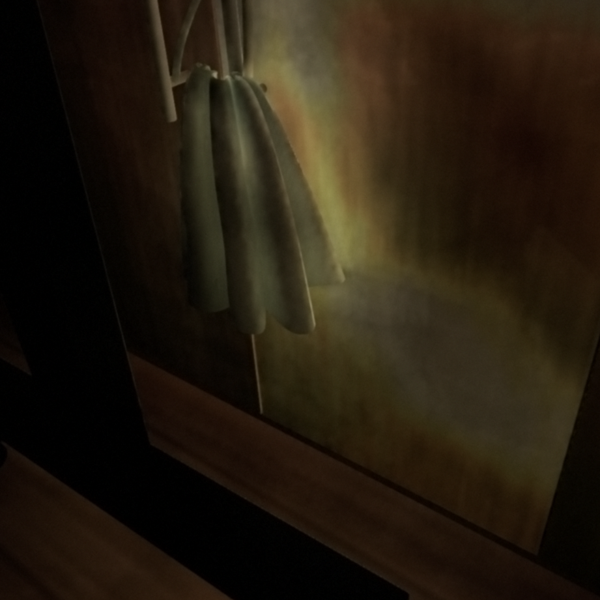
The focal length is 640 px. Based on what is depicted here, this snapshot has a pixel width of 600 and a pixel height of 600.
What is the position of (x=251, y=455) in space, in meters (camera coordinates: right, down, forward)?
(-0.070, 0.222, 0.912)

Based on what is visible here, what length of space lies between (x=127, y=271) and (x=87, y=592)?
0.394 meters

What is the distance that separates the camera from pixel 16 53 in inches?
16.68

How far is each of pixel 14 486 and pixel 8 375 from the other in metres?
0.193

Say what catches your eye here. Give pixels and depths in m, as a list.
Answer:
- rag [251,247]: 0.548 m

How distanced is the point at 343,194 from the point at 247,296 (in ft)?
0.405

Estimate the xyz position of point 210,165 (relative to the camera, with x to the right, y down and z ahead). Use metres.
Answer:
(-0.075, -0.114, 0.540)

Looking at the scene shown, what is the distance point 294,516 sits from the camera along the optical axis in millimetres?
827

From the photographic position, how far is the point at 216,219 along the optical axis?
56.9 cm

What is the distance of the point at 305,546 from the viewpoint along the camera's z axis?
0.576m

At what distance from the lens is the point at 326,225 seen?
0.591 meters

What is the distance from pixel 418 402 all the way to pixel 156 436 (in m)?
0.467

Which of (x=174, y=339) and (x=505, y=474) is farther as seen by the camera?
(x=174, y=339)

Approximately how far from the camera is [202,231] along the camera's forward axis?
1.885 ft

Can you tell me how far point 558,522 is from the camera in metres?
0.608

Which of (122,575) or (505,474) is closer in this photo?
(505,474)

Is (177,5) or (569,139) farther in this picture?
(177,5)

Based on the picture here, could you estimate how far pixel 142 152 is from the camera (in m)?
0.699
